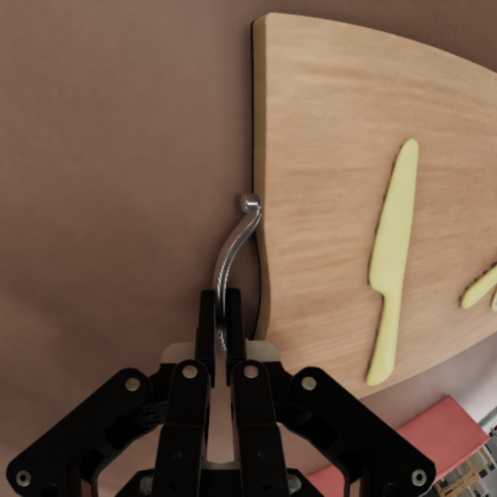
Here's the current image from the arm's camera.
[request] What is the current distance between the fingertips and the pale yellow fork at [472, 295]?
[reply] Approximately 18.0 cm
